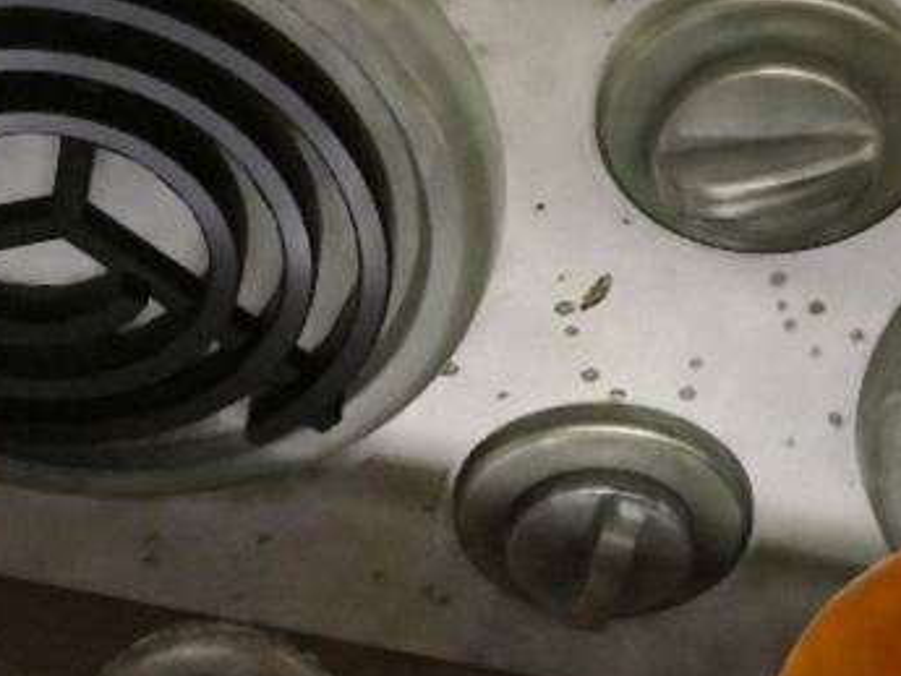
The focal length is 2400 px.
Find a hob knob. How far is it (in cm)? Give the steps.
Location: (808, 168)
Endpoints: (650, 143), (882, 143)
Apparent size = 882 - 650 = 232 px
True size ~ 3.4 cm
Depth = focal length * true size / apparent size = 2400 * 3.4 / 232 = 35.2 cm
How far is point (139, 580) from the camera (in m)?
0.451
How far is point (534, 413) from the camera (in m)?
0.416
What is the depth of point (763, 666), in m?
0.462
